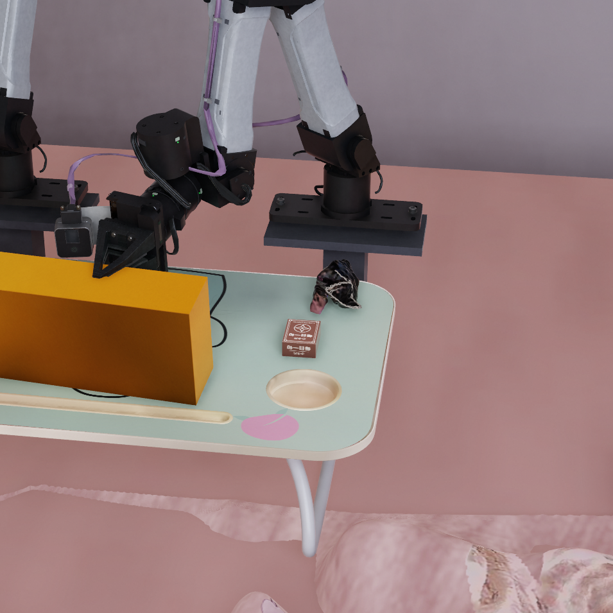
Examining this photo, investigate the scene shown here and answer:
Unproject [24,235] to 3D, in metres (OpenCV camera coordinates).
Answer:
(-0.386, -0.097, 2.173)

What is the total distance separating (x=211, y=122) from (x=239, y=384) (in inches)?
12.37

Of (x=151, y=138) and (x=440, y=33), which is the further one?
(x=440, y=33)

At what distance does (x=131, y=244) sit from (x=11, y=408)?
22.5cm

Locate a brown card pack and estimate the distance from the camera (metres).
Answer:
[294,334], 1.861 metres

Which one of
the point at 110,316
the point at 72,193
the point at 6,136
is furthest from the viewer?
the point at 6,136

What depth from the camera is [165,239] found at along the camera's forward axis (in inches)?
71.73

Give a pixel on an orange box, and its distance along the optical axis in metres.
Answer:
(128, 316), 1.707 metres

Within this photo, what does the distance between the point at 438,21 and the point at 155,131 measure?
1828mm

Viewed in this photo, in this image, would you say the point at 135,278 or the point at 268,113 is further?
the point at 268,113

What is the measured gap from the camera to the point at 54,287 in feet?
5.678

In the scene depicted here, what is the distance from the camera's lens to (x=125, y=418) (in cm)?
173.7

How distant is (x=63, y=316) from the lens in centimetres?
173.0

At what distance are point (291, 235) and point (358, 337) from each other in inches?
10.27

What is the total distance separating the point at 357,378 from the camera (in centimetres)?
181.6

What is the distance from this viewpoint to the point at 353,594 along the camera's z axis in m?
1.744

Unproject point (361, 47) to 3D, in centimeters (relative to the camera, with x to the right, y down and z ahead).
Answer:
(12.3, -58.3, 357.6)

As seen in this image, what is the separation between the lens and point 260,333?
6.245 ft

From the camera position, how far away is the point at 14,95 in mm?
2059
